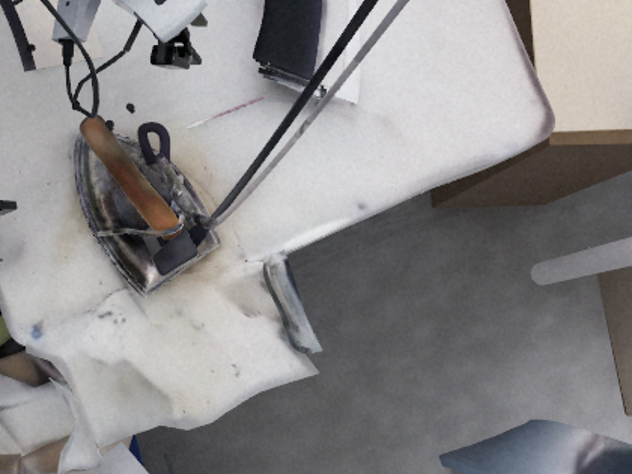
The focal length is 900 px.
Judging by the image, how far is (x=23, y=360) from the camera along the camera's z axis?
58.30 inches

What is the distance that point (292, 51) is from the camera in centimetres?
121.2

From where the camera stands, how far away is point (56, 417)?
1459 millimetres

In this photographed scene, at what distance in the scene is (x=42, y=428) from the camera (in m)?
1.451

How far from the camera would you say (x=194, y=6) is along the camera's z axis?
3.023 ft

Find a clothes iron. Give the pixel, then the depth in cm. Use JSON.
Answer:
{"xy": [145, 211], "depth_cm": 108.6}

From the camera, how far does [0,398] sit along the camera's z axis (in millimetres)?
1448

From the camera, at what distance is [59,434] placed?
1.454m

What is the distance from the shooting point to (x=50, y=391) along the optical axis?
146.6cm
